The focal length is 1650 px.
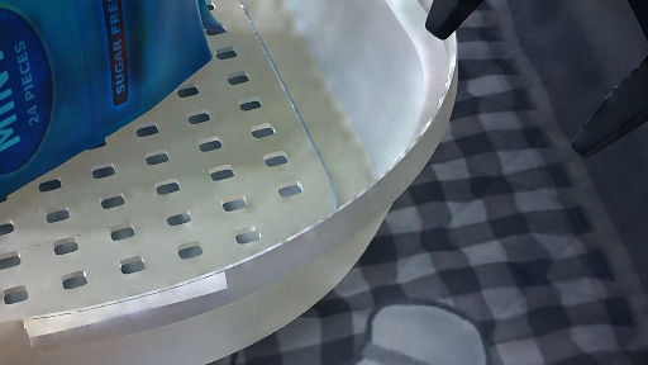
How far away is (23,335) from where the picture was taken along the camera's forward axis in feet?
1.231

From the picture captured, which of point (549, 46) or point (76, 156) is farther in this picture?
point (549, 46)

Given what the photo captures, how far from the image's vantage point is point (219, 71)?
533 millimetres

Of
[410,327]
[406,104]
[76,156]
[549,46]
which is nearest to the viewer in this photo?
[410,327]

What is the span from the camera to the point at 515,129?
0.508 m

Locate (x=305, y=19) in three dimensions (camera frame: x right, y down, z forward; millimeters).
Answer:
(-6, -54, 547)

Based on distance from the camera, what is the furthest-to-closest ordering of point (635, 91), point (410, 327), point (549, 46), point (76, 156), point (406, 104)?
point (549, 46), point (76, 156), point (406, 104), point (410, 327), point (635, 91)

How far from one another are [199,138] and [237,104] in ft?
0.066

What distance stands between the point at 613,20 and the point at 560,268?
0.423ft

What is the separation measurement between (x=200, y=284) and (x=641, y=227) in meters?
0.146

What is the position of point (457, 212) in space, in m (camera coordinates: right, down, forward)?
(0.039, 0.009, 0.477)

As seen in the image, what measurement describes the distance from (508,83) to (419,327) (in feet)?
0.392

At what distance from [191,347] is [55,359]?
0.116 feet

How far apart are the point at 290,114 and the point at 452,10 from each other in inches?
5.08

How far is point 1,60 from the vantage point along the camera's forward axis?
0.457m

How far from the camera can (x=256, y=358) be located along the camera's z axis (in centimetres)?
43.6

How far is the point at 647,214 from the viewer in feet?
1.540

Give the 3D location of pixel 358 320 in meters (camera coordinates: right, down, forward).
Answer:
(0.009, 0.037, 0.445)

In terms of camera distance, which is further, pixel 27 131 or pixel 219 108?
pixel 219 108

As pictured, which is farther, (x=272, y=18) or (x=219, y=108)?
(x=272, y=18)

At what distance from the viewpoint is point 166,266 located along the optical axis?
456 millimetres

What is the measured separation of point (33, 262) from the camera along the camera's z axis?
1.518ft

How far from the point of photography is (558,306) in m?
0.440
